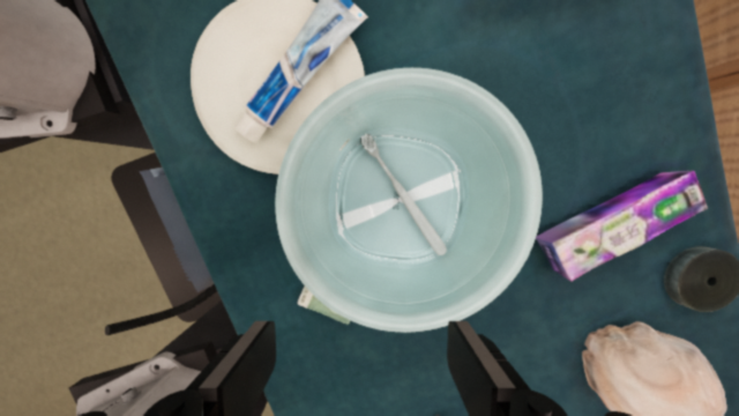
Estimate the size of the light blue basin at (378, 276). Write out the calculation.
True size ≈ 25.6 cm
Edge pixels: (314, 294), (503, 105)
Size in the image = √((503 - 314)² + (294 - 105)²) = 267 px
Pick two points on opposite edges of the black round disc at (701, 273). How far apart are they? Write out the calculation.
True size ≈ 8.8 cm
Edge pixels: (701, 246), (701, 311)
Size in the image = 311 - 246 = 65 px
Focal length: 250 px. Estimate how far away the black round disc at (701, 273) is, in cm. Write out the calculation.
Depth = focal length × true size / size in the image = 250 × 8.8 / 65 = 33.8 cm
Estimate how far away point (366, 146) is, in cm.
30.0
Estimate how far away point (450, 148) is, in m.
0.314
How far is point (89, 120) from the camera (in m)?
0.314
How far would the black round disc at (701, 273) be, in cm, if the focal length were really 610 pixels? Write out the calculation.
Depth = focal length × true size / size in the image = 610 × 8.8 / 65 = 82.6 cm
